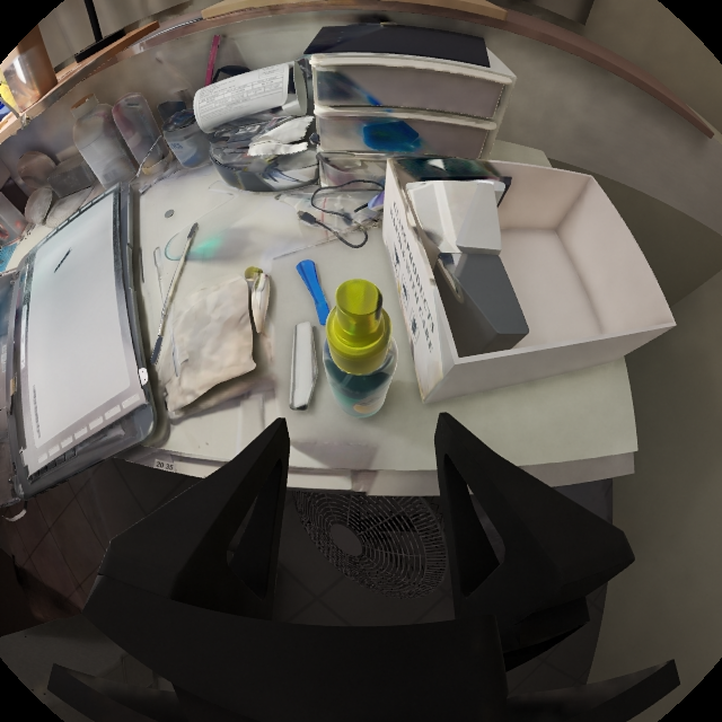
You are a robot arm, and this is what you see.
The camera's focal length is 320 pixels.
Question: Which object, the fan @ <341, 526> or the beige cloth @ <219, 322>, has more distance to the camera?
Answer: The fan.

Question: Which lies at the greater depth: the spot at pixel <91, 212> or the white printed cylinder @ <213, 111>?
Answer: The spot at pixel <91, 212>.

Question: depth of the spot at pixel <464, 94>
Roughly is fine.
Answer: 20 centimeters.

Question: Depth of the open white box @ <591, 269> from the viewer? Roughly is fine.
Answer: 27 centimeters.

